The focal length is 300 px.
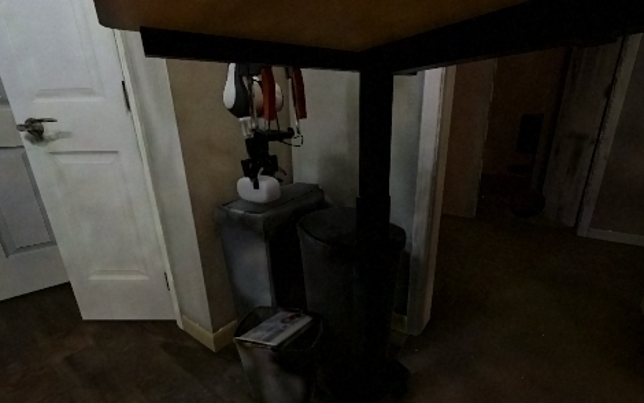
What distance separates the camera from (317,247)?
0.93 meters

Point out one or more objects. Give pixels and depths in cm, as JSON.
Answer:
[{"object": "small grey bin", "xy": [261, 365], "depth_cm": 89.4}, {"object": "white door", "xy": [88, 143], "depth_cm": 119.6}, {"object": "white headset", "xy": [269, 189], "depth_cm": 100.5}]

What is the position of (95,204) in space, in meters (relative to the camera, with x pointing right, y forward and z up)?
(-0.935, 1.266, -0.022)

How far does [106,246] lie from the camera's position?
1.31m

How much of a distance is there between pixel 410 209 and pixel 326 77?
0.63 m

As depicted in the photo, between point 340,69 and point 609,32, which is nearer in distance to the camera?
point 609,32

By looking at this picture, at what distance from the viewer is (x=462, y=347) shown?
1159 mm

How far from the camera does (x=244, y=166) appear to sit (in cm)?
97.3

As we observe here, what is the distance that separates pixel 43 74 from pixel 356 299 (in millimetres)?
1368

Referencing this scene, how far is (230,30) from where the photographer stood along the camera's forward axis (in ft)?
1.62

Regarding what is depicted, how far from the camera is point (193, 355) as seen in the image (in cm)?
119.2

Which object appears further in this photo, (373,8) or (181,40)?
(181,40)

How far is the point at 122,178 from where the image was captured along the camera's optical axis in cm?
123.5

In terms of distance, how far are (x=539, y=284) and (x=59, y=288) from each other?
2.74 m

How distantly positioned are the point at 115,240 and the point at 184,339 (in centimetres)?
52.1

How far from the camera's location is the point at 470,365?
1071mm

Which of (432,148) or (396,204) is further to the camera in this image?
(396,204)

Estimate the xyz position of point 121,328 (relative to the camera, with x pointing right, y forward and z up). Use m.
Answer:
(-0.925, 1.379, -0.598)
